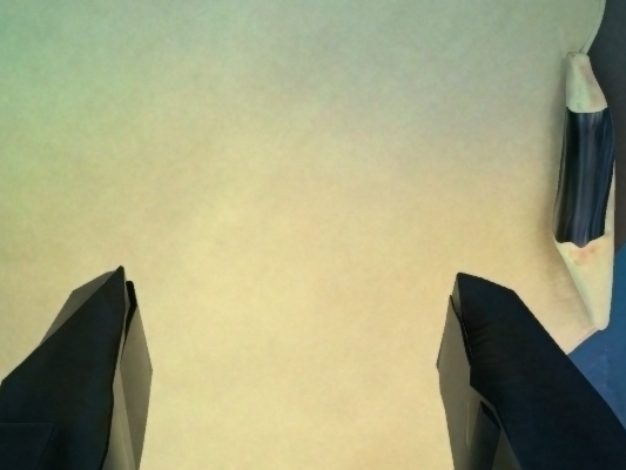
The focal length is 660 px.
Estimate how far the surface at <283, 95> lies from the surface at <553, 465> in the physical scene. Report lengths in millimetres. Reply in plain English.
roughly 154 millimeters
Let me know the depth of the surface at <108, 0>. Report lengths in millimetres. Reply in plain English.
I'd say 191 millimeters.
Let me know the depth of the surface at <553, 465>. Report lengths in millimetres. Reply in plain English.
About 80 millimeters from the camera.
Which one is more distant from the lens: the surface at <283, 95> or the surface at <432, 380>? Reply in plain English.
That would be the surface at <432, 380>.
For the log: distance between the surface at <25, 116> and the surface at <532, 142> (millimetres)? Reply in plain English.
I get 168 millimeters.
